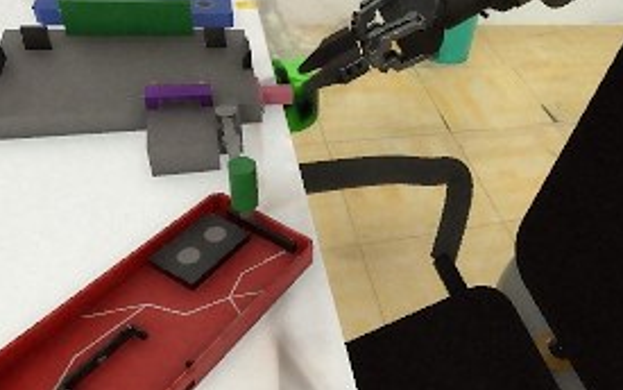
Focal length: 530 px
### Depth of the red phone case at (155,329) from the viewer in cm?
33.6 cm.

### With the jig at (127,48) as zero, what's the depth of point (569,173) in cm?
12.9 cm.

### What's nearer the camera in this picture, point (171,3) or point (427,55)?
Point (427,55).

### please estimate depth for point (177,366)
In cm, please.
32.0 cm.

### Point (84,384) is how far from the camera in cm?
31.5 cm.

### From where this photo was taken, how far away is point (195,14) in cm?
58.4 cm.

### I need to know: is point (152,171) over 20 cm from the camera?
Yes.

